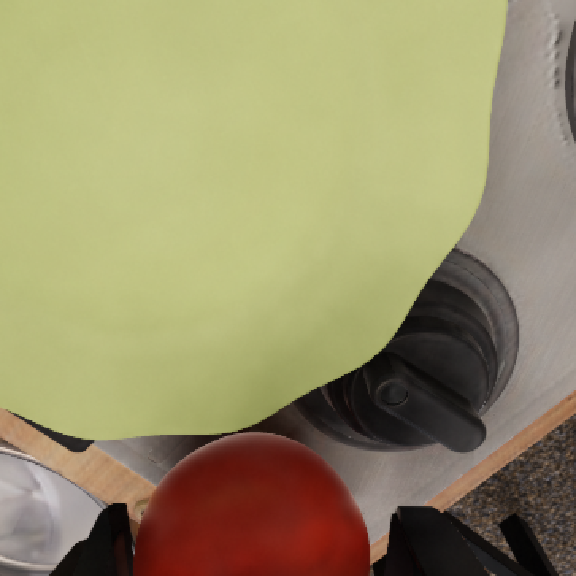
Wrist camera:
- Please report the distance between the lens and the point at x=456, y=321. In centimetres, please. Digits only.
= 10
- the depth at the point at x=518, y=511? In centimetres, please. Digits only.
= 85
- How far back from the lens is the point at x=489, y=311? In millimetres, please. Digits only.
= 105
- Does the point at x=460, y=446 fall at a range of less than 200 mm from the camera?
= Yes
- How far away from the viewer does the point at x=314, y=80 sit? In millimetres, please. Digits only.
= 67
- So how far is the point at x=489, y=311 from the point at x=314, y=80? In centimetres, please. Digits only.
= 6
